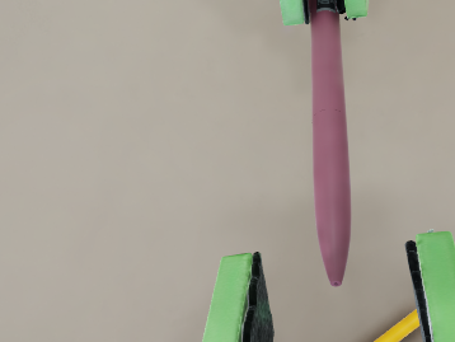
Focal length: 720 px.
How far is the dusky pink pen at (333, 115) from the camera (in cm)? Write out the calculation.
Real size ≈ 1.0 cm
Endpoints: (311, 117), (346, 115)
Size in pixels = √((346 - 311)² + (117 - 115)²) = 35 px
Depth = focal length · real size / size in pixels = 720 · 1.0 / 35 = 20.6 cm
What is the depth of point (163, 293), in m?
0.399
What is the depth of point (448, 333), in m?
0.122
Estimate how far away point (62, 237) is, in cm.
41.3
